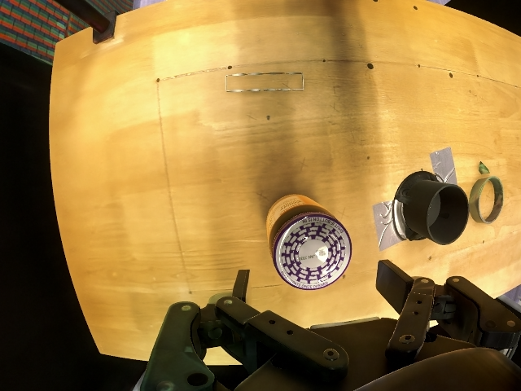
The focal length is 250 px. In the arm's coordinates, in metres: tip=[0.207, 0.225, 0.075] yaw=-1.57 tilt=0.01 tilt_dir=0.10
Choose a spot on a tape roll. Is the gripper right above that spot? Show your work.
Tape roll: pixel (498, 196)
Going straight down, the gripper lands at: (304, 255)
Error right in the image: about 0.392 m
Error up in the image: about 0.021 m
Image right, in the arm's axes = (cos(yaw), sin(yaw)) = (cos(-1.57), sin(-1.57)) = (0.001, -1.000)
Image up, in the arm's axes = (-sin(yaw), cos(yaw)) = (1.000, 0.001)
Move = error right * image right + error up * image up = 0.392 * (0.001, -1.000) + 0.021 * (1.000, 0.001) = (0.021, -0.392) m
New position = tip + move = (0.207, 0.225) + (0.021, -0.392) = (0.228, -0.167) m
Length of the move = sqrt(0.021^2 + (-0.392)^2) = 0.393 m
Lined up (within 0.02 m)? 0.393 >= 0.02, so no
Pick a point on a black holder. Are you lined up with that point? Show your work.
Black holder: pixel (417, 208)
Going straight down, the gripper lands at: (304, 255)
Error right in the image: about 0.166 m
Error up in the image: about 0.017 m
Image right, in the arm's axes = (cos(yaw), sin(yaw)) = (cos(-1.57), sin(-1.57)) = (0.001, -1.000)
Image up, in the arm's axes = (-sin(yaw), cos(yaw)) = (1.000, 0.001)
Move = error right * image right + error up * image up = 0.166 * (0.001, -1.000) + 0.017 * (1.000, 0.001) = (0.017, -0.166) m
New position = tip + move = (0.207, 0.225) + (0.017, -0.166) = (0.224, 0.059) m
Length of the move = sqrt(0.017^2 + (-0.166)^2) = 0.167 m
Lined up (within 0.02 m)? 0.167 >= 0.02, so no
